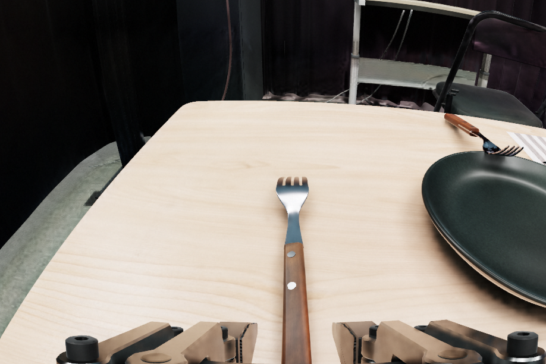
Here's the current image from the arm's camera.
end effector lateral offset to the dark plate at (477, 197): right by 173 millimeters
jaw tip to the wooden handled utensil at (296, 304) distance: 36 millimeters
jaw alignment to pixel (275, 305): left by 12 millimeters / up by 3 millimeters
TCP to the fork at (492, 150) along tool axis: 148 millimeters
end effector tip to pixel (367, 216) distance: 149 millimeters
tip-to-pixel (89, 220) offset: left by 185 millimeters / up by 62 millimeters / forward by 115 millimeters
the fork at (492, 150) offset left or right of the gripper: right by 216 millimeters
